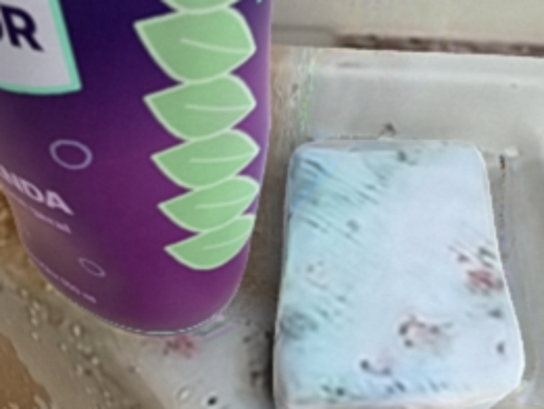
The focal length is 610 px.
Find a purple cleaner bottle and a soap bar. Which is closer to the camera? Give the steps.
Purple cleaner bottle: at (46, 5), depth ~ 7.7 cm
Soap bar: at (357, 243), depth ~ 15.5 cm
Comparison: 7.7 < 15.5
Answer: purple cleaner bottle
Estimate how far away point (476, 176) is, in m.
0.167
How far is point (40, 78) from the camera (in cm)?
8.6
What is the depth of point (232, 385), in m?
0.161
